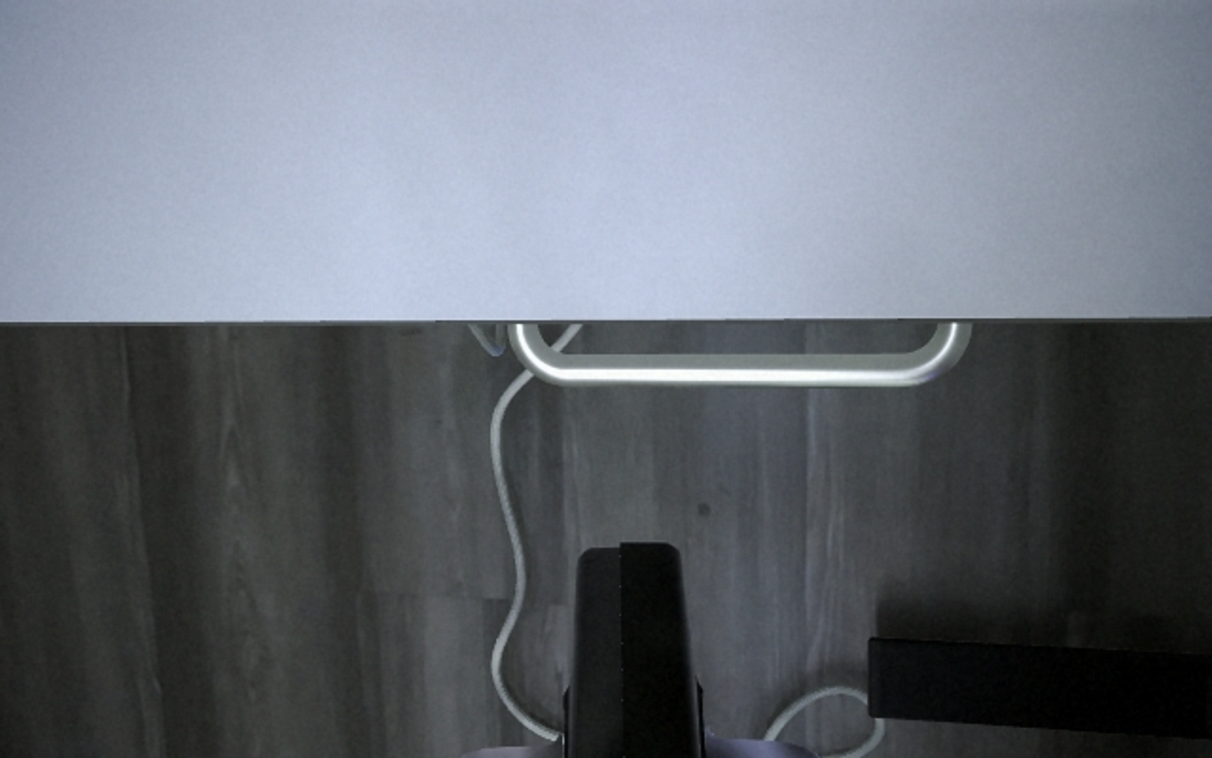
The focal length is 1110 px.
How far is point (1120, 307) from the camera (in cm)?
12.0
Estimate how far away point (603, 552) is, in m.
0.117
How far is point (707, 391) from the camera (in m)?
1.020
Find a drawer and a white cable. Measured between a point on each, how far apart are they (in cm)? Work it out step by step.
Drawer: pixel (633, 366), depth: about 26.4 cm
White cable: pixel (517, 381), depth: about 104.2 cm
Gap in the image plane: about 8.9 cm
Depth gap = 104.2 - 26.4 = 77.8 cm
Straight-line distance = sqrt(gap in the image plane^2 + depth gap^2) = sqrt(8.9^2 + 77.8^2) = 78.3 cm
